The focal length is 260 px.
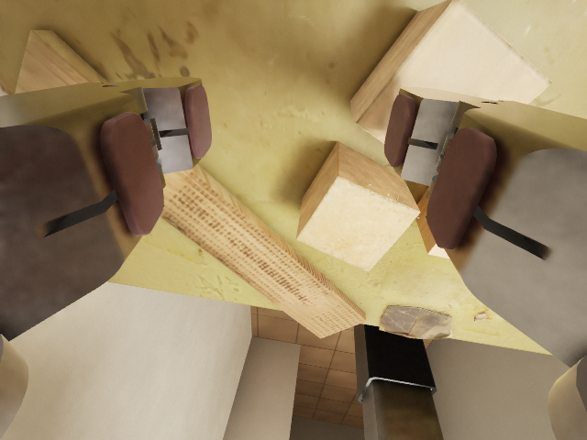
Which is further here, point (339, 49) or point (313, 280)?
point (313, 280)

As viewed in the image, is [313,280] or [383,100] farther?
[313,280]

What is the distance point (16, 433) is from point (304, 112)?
53.8cm

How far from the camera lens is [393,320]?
406mm

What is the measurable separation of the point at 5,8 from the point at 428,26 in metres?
0.353

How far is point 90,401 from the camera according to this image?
18.05 inches

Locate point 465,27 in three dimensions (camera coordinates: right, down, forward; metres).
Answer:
(0.091, -0.102, 0.138)

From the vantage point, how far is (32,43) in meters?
0.226

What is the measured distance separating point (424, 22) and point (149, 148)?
178 mm

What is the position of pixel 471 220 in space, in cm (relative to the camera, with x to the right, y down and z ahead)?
(4.2, 0.0, 6.1)

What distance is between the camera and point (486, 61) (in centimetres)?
14.5

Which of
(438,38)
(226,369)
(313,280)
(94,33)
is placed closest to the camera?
(438,38)

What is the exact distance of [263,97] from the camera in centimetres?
24.6

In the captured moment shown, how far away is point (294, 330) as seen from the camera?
1903 millimetres

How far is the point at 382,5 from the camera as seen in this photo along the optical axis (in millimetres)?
196

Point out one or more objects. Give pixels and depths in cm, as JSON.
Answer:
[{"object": "brown ribbed wooden board", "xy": [269, 274], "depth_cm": 36.5}, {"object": "light wooden block", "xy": [362, 224], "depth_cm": 22.0}, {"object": "grey-brown sandpaper", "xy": [428, 324], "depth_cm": 40.2}]

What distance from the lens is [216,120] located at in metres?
0.265

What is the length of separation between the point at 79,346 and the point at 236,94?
1.526 feet
